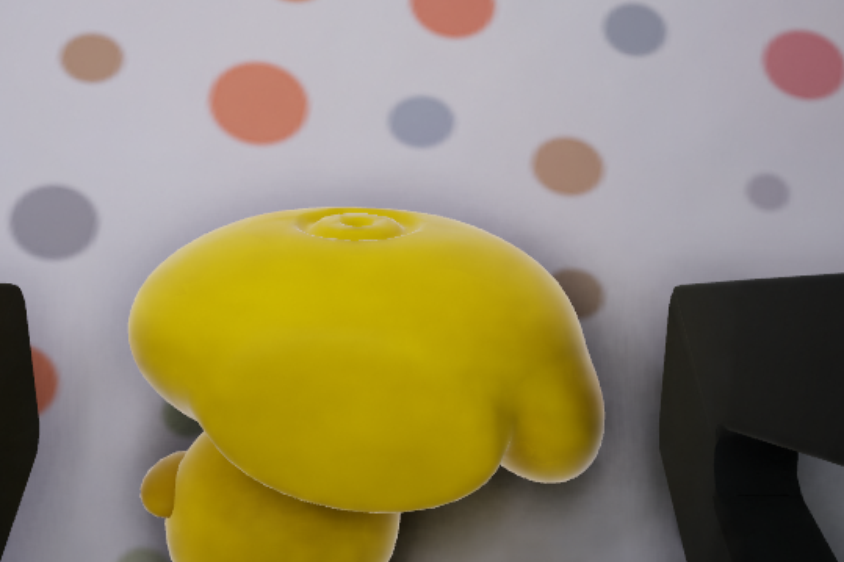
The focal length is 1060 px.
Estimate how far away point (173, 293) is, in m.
0.08
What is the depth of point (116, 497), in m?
0.10
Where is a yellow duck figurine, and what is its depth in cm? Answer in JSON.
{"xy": [481, 368], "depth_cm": 7.4}
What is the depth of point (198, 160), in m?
0.11
